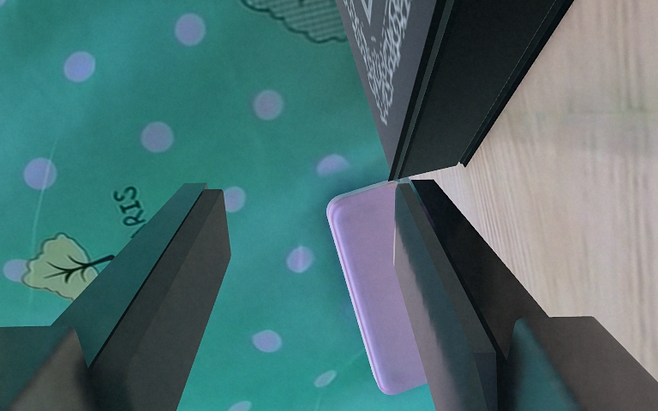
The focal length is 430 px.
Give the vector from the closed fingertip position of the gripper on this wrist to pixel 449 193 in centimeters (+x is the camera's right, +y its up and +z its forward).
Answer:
(9.2, 1.1, 23.6)

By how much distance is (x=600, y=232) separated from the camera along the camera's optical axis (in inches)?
6.71

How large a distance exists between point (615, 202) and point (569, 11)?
71 millimetres

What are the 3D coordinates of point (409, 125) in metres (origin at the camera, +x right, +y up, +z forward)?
(0.039, 0.039, 0.207)

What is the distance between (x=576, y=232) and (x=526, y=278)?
63 mm

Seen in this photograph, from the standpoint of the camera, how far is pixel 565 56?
0.159m

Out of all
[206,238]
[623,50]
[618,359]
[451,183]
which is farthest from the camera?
[451,183]

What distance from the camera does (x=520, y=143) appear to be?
0.673 ft

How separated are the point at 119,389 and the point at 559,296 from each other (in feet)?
0.730

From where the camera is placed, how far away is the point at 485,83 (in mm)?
187

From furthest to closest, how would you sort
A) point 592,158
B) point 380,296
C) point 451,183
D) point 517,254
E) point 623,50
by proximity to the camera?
1. point 380,296
2. point 451,183
3. point 517,254
4. point 592,158
5. point 623,50

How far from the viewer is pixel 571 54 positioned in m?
0.156

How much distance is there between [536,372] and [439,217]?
3.3 cm

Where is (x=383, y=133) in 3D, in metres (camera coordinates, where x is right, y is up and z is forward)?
(0.034, 0.045, 0.265)

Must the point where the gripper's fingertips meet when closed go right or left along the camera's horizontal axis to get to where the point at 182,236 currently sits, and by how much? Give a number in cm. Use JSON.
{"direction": "left", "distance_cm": 1.7}

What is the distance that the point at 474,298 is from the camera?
45 mm

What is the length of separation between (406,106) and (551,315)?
135 mm

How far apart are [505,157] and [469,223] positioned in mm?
179

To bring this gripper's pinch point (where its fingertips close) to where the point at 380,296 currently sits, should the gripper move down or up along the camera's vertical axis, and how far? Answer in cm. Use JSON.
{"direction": "down", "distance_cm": 8.4}

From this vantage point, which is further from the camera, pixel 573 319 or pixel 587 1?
pixel 587 1

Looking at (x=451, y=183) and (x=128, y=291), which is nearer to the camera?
(x=128, y=291)

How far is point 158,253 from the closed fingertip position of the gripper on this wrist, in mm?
30

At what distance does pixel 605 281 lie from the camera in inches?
6.96

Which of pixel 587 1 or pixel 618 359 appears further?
pixel 587 1

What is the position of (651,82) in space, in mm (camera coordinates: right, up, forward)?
(97, 37, 128)

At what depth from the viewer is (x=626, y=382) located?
0.029 m

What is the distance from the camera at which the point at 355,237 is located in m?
0.396
